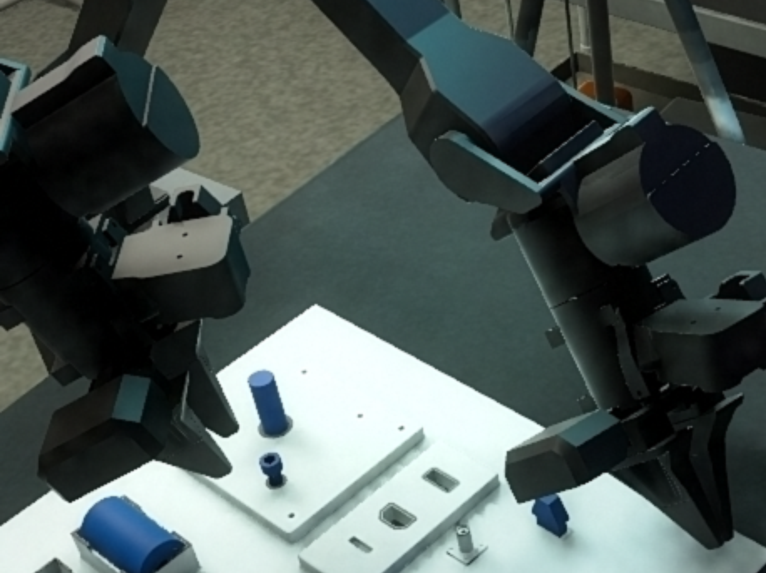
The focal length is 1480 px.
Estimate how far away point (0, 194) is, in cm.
68.3
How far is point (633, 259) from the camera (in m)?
0.738
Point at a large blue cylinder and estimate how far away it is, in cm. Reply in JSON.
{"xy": [144, 553], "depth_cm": 81.6}
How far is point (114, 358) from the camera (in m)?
0.734
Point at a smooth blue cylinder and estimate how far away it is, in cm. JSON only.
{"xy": [261, 380], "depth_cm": 88.9}
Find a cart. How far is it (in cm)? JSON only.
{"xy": [714, 27], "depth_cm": 200.0}
